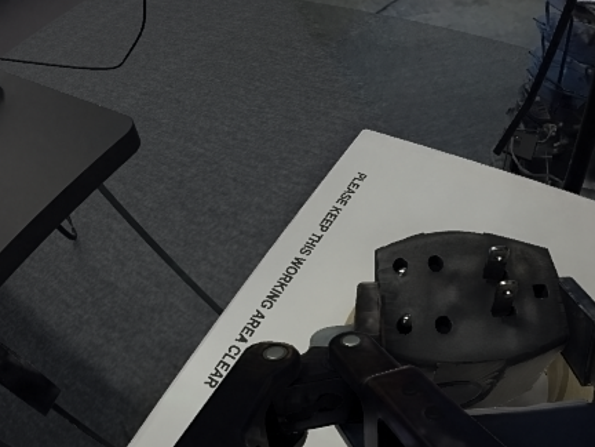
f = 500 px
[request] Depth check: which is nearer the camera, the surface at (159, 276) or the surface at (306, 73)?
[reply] the surface at (159, 276)
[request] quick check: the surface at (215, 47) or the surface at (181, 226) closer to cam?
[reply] the surface at (181, 226)
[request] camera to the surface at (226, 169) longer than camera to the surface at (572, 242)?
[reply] yes
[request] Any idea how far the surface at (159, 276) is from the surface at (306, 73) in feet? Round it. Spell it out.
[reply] three feet
